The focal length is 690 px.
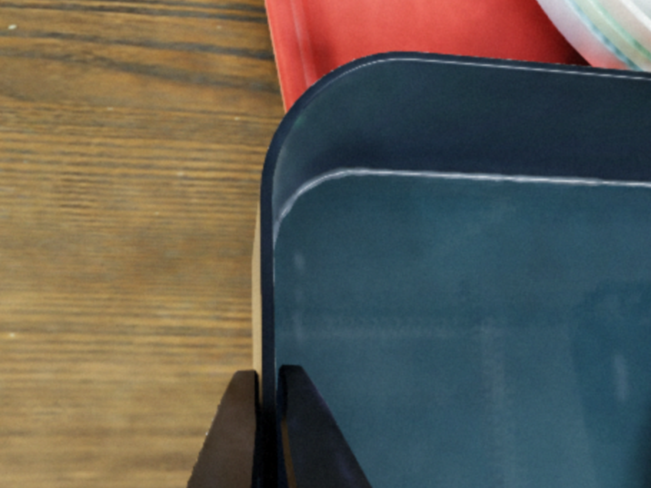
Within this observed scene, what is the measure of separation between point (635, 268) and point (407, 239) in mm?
46

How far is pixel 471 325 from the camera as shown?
129 mm

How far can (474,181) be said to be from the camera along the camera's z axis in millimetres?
136

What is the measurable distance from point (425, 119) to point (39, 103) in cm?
11.7

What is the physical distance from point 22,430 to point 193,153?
0.279ft

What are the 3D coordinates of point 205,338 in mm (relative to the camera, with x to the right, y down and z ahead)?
(-32, 25, 184)

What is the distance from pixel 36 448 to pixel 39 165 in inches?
2.89

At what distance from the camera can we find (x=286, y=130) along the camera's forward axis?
0.093 meters

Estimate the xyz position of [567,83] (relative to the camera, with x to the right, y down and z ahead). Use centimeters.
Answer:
(3.7, -2.5, 11.0)

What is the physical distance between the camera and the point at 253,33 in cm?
20.3

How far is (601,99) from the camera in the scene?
0.115 metres

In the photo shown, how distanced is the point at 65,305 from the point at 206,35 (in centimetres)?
8.7

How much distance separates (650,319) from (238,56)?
0.126 metres

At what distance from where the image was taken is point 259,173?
0.196 meters

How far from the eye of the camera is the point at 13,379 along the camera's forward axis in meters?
0.169

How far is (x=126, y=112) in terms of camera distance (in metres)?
0.188

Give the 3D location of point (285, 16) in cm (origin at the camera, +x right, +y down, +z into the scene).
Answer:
(-1.1, -6.1, 18.5)

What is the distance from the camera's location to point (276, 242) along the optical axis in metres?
0.123
